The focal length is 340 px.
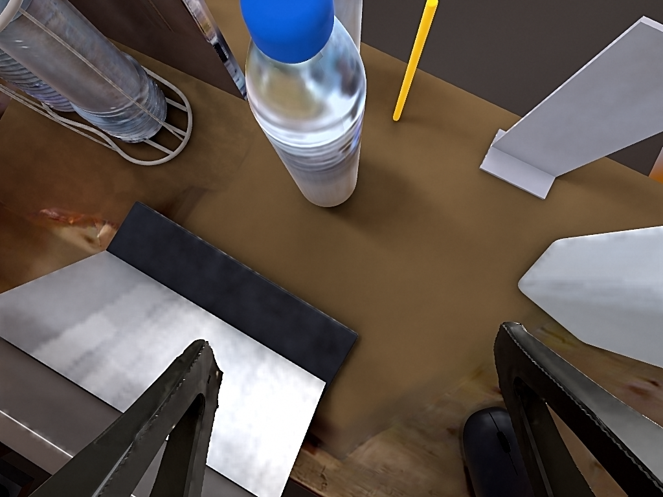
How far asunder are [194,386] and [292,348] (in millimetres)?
215

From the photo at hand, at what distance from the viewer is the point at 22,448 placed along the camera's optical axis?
0.128 m

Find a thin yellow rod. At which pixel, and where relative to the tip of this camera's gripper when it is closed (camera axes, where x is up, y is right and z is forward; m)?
(401, 102), offset (0.150, 0.051, 0.180)

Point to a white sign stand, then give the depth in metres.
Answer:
(597, 113), 0.211 metres

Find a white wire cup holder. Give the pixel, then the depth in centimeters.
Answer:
[15, 6], 15.6 centimeters

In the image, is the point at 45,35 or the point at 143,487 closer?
the point at 143,487

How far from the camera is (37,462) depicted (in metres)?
0.127

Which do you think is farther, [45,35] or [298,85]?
[45,35]

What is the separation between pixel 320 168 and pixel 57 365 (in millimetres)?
206

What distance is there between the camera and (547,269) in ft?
0.869

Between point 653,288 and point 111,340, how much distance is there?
327 mm

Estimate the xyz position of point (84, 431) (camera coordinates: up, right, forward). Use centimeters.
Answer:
(-8.4, -11.3, 15.5)

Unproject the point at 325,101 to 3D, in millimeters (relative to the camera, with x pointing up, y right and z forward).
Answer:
(57, -2, 130)

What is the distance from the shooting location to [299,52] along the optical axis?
0.351 feet

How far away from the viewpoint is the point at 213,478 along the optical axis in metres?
0.191

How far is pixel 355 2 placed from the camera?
0.209 metres

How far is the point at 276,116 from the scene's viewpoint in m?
0.137

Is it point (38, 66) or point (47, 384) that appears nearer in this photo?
point (47, 384)

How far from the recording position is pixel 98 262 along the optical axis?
29.5 cm
